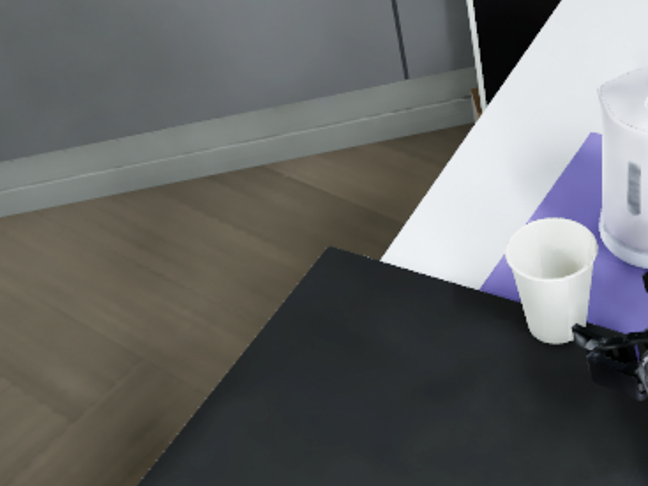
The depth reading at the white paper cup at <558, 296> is 1.2m.
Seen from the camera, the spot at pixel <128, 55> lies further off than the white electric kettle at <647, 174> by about 1.3m.
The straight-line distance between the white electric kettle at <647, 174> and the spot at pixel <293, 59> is 1.4m.
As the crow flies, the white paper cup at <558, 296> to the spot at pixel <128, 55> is 1.6m.
